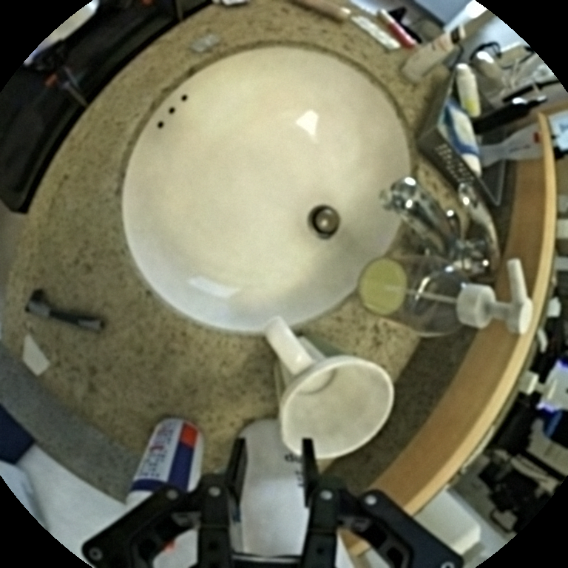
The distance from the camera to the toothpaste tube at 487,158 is 23.3 centimeters.
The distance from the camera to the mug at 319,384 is 24.8 centimeters.
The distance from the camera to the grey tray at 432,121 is 21.9 centimeters.
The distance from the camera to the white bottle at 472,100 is 22.1 centimeters.
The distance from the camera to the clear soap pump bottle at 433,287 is 14.6 centimeters.
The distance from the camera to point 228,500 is 6.7 centimeters.
